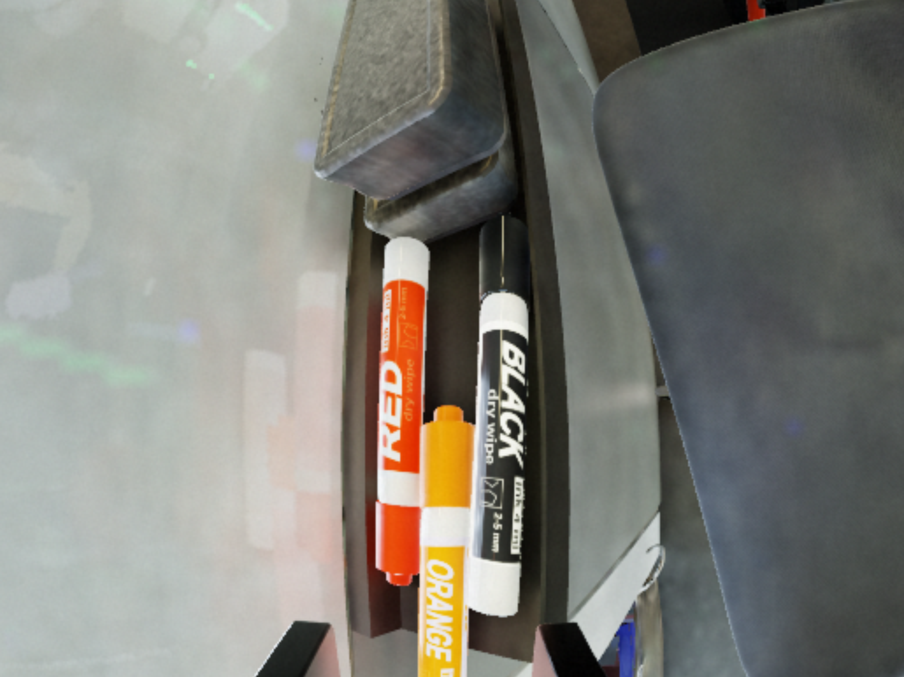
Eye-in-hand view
**Question:** From the wrist camera view, how far is the whiteboard eraser at (390, 71) from the fingertips? Use inches. Digits only.
**Answer:** 5.6

**Question:** What's the remaining forward stroke to the orange marker at (437, 658)? Use inches. Digits only.
**Answer:** 2.2

**Question:** Say the depth of the red marker at (399, 470). Use inches. Digits only.
**Answer:** 5.5

